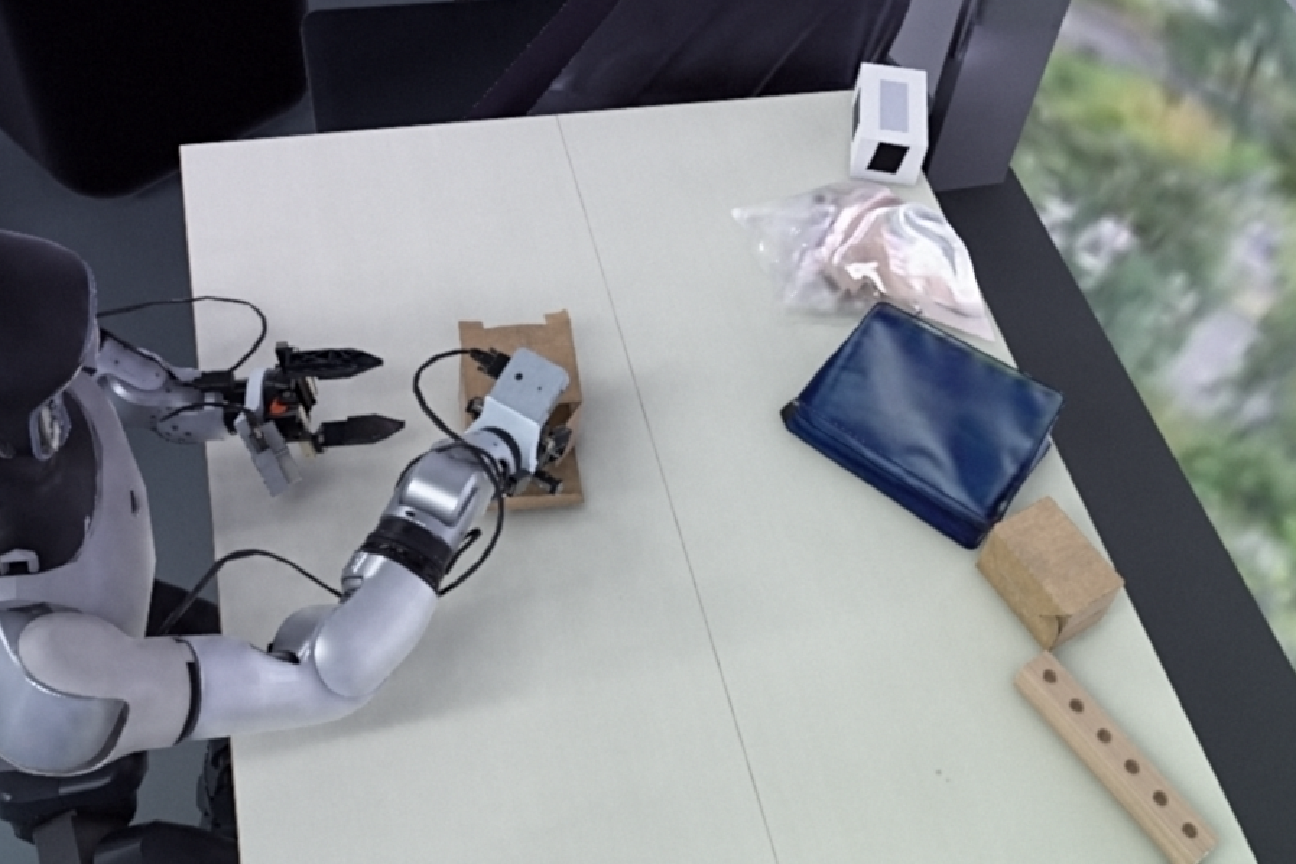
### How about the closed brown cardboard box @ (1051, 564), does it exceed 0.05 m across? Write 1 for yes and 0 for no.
1

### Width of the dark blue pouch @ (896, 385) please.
Around 0.22 m.

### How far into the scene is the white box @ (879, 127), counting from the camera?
Around 1.65 m.

